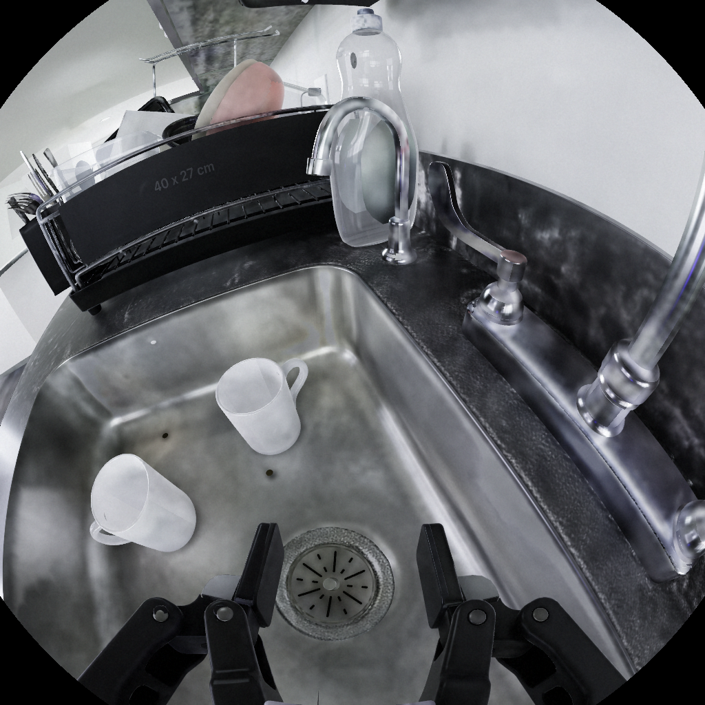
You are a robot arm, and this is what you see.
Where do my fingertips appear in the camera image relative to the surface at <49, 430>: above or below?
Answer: below
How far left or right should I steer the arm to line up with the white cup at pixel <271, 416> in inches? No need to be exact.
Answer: 3in to the left
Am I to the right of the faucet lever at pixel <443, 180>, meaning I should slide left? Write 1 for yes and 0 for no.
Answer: 0
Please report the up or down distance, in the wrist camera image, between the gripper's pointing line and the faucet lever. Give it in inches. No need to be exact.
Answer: 7in up
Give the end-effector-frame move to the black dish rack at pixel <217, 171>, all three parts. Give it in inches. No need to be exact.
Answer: 6in to the left, 9in up, 8in forward
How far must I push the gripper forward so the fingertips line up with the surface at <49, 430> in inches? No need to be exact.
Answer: 4in
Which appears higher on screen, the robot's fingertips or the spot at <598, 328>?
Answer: the spot at <598, 328>
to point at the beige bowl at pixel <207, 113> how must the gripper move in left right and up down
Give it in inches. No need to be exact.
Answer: 6in to the left, 12in up
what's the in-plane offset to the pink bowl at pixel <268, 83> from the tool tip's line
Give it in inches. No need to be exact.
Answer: 4in to the left, 13in up
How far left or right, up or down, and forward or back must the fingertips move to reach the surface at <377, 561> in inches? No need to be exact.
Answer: 1in to the right, 5in down, 3in forward
